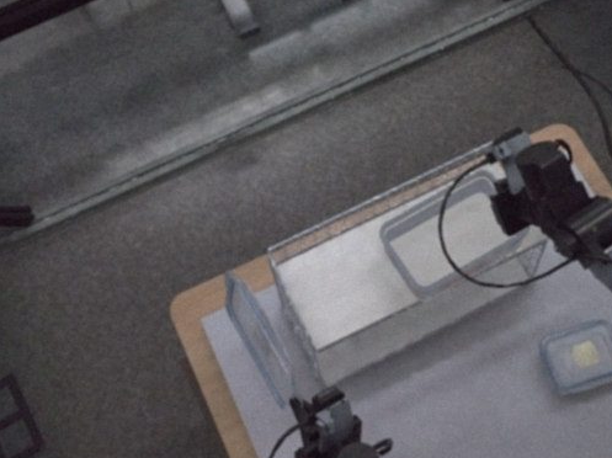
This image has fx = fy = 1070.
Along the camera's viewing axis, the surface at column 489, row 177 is one hundred fifty-nine centimetres out.
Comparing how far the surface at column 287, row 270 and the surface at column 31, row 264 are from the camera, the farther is the surface at column 31, row 264.
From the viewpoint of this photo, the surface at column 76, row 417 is two hundred thirty-eight centimetres away.
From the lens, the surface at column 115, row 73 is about two hundred seventy-two centimetres away.
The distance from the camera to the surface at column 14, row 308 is two hundred forty-nine centimetres.
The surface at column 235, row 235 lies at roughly two hundred fifty-two centimetres from the camera.
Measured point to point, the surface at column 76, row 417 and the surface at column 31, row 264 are thirty-nine centimetres apart.
